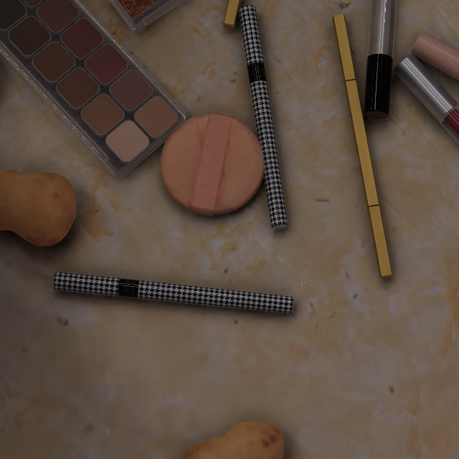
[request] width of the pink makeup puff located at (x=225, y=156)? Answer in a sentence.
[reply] The real width of the pink makeup puff located at (x=225, y=156) is roughly 0.058 m.
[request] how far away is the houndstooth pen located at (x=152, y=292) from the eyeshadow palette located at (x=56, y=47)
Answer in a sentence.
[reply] The straight-line distance between the eyeshadow palette located at (x=56, y=47) and the houndstooth pen located at (x=152, y=292) is 0.150 m.
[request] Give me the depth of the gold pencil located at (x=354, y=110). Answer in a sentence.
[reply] The camera's distance to the gold pencil located at (x=354, y=110) comes out to 0.876 m.
